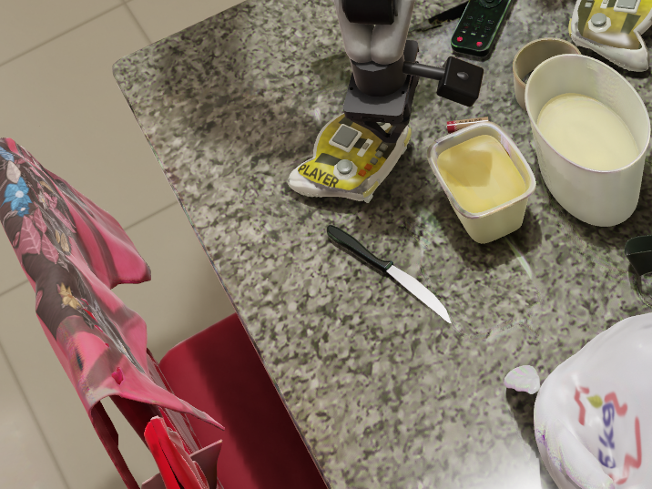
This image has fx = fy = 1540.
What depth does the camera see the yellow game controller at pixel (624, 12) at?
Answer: 1.84 metres.
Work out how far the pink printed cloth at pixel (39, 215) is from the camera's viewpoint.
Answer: 1.63 metres.
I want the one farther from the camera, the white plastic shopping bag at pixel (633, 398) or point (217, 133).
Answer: Point (217, 133).
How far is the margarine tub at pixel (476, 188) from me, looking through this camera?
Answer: 1.72 metres.
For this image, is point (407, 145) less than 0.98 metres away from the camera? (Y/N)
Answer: N.
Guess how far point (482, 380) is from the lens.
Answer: 1.65 metres.
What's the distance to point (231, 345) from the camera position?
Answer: 2.03 metres.
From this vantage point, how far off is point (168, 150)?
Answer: 1.89 metres.
